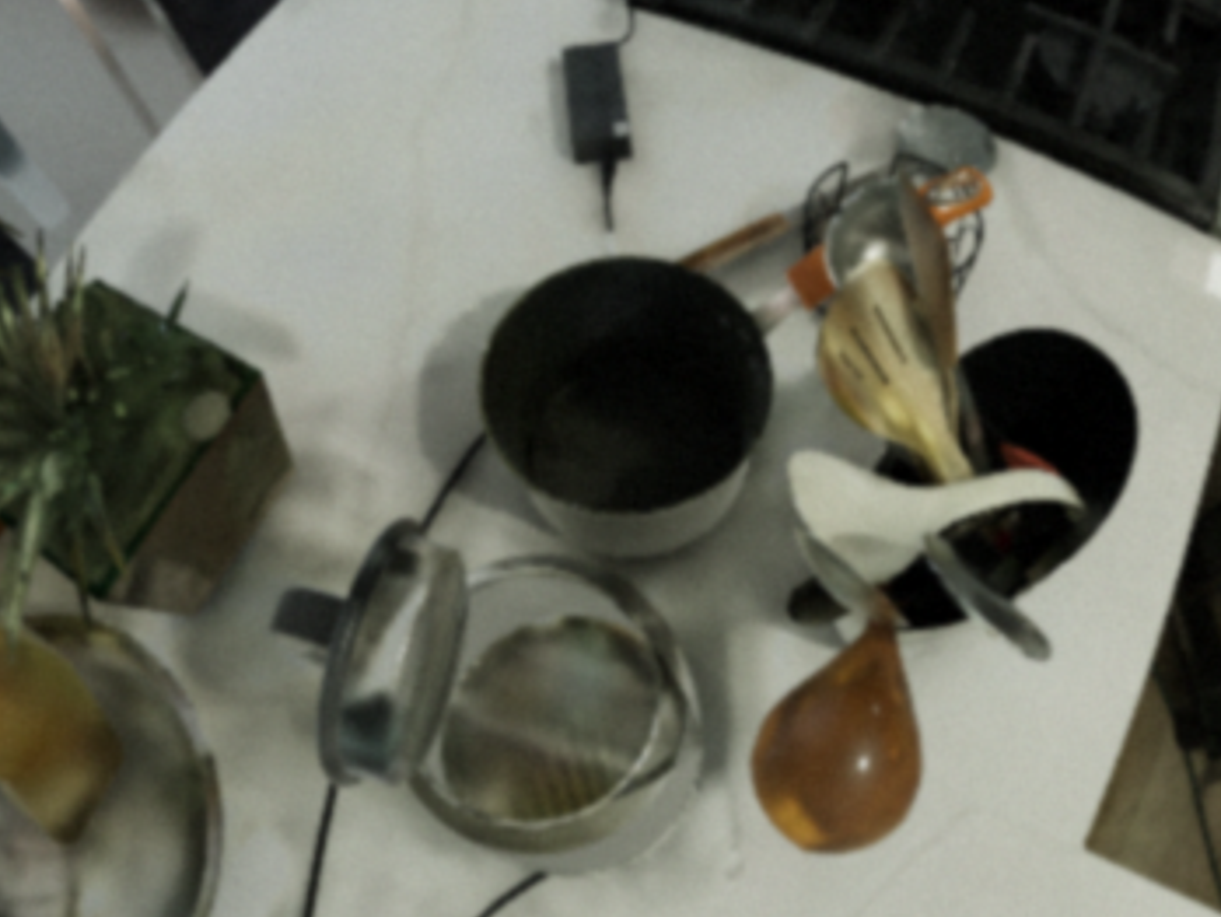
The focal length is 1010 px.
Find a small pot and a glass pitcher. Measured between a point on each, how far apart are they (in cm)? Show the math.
Small pot: pixel (687, 386), depth ≈ 68.6 cm
Glass pitcher: pixel (544, 708), depth ≈ 57.2 cm
Difference in the image plane ≈ 22.3 cm
Depth difference = 68.6 − 57.2 = 11.4 cm
Total distance = √(difference in the image plane² + depth difference²) = √(22.3² + 11.4²) = 25.0 cm
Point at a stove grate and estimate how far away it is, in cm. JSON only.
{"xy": [1159, 176], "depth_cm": 68.4}
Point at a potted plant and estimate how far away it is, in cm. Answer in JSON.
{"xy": [75, 460], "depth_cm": 51.1}
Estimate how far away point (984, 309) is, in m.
0.683
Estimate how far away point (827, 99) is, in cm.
76.4
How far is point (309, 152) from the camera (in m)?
0.809
